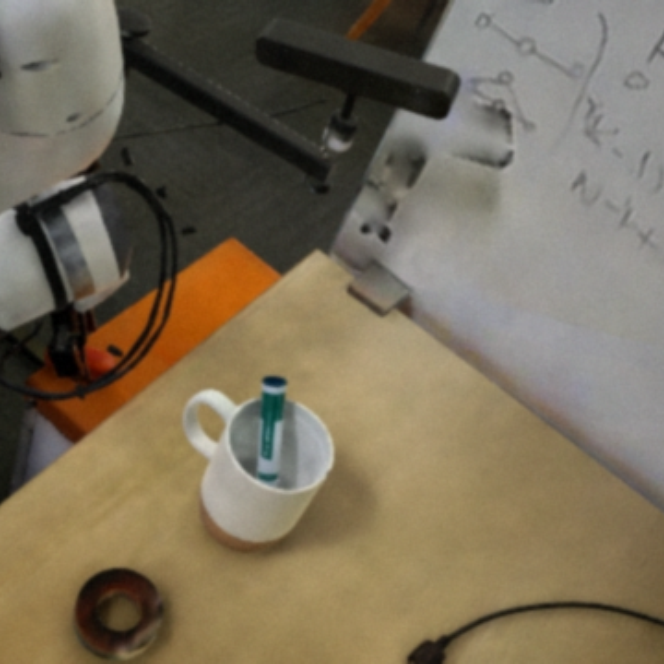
- What's the actual width across the tape roll?
- 0.066 m
- What's the range from the camera to the white mug?
- 0.746 m
- Distance of the black cable from the lens?
- 0.773 m
